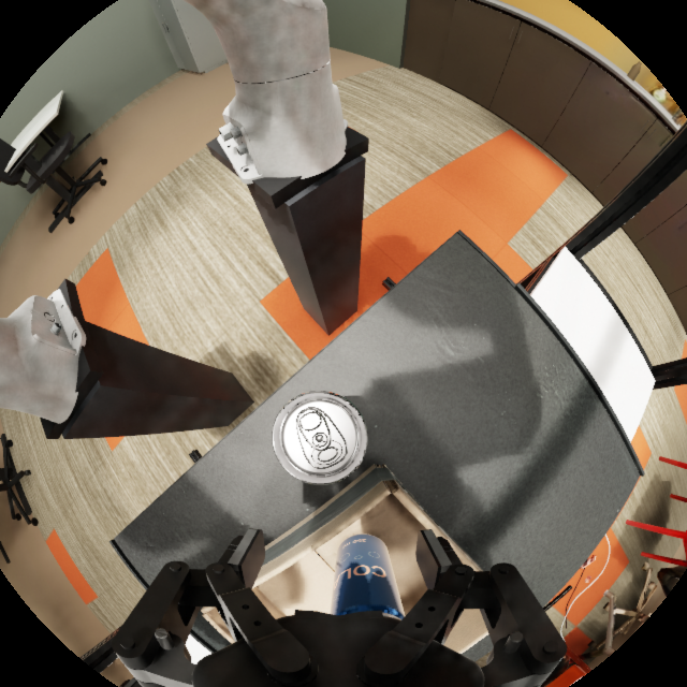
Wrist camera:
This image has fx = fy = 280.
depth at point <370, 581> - 0.152 metres.
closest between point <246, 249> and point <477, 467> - Point <477, 467>.
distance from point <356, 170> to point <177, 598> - 0.471 metres.
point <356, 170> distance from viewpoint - 0.365 metres.
